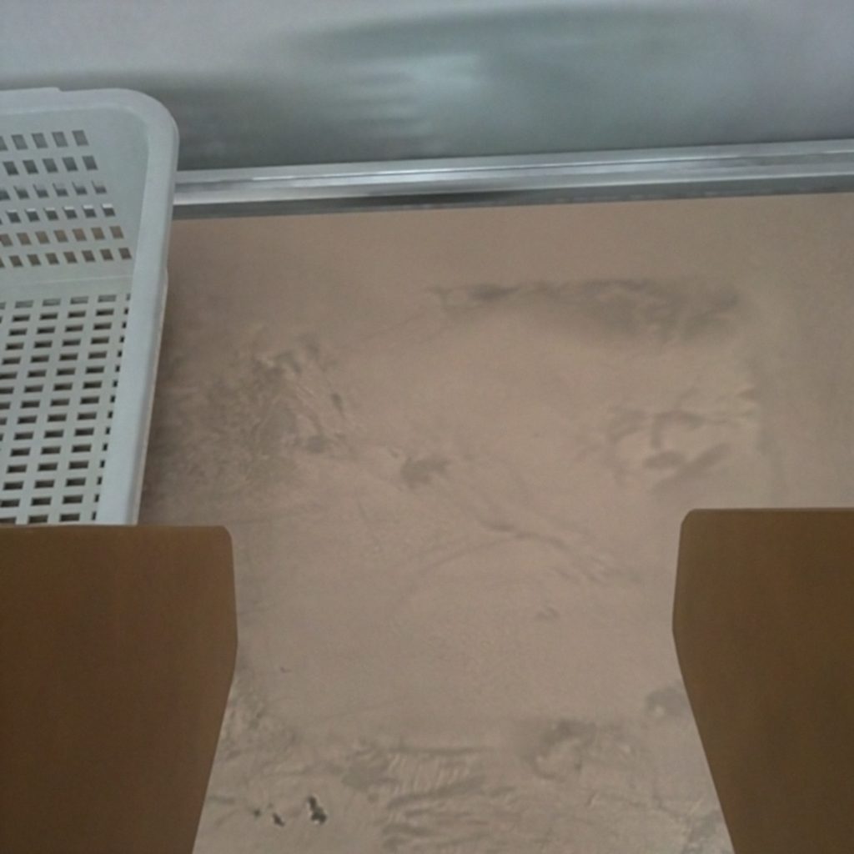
Input: What's the distance from the claw tips to the white basket at (126, 127) in mm?
Output: That's about 415 mm.
Input: How much do the fingers need to go left or right to get in line with the spot at pixel (700, 404) in mm?
Output: 135 mm to the right, more or less.
Input: Fingertips: closer than 100 mm to the spot at pixel (155, 226)? Return a boolean.
Output: False
Input: What is the depth value of the spot at pixel (530, 852) in mm?
Output: It's about 360 mm away.
Input: In the gripper's own frame, what is the left/right and up/down move toward the spot at pixel (530, 852) in mm?
Output: Shift it 38 mm to the right and 222 mm down.
